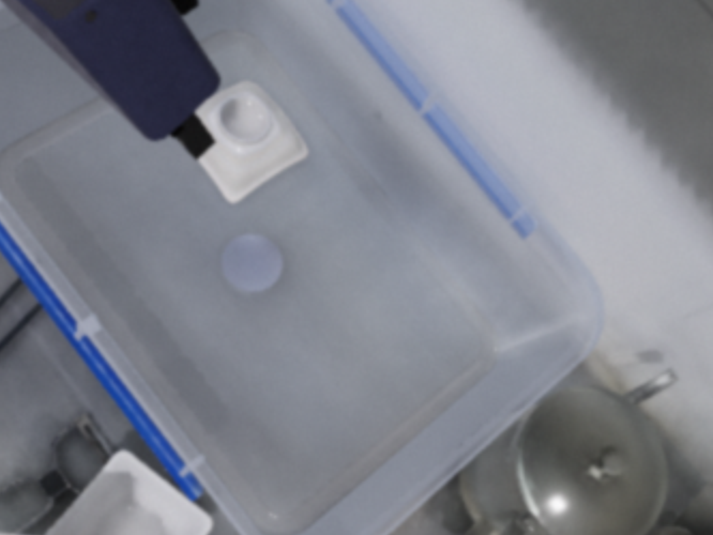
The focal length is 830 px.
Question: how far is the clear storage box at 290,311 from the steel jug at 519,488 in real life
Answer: A straight line from the steel jug at 519,488 to the clear storage box at 290,311 would be 22.8 cm long.

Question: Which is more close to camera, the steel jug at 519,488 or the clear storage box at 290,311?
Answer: The steel jug at 519,488 and the clear storage box at 290,311 differ in depth, and the closer of them is the steel jug.

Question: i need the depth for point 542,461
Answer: In camera coordinates, point 542,461 has a depth of 51.8 cm.

